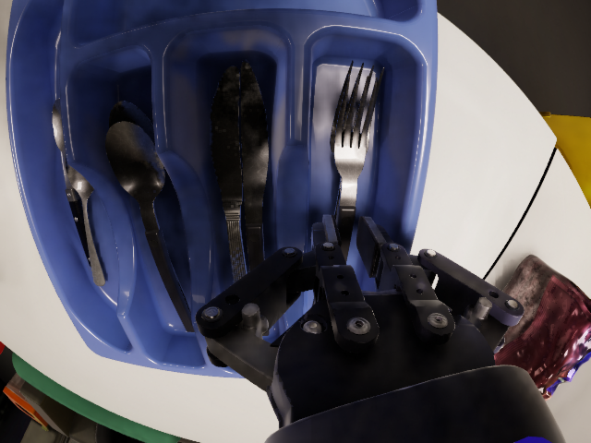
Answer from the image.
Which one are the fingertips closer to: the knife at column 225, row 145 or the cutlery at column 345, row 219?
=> The cutlery.
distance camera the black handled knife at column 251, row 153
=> Around 0.161 m.
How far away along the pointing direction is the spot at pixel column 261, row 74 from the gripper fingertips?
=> Around 0.017 m.
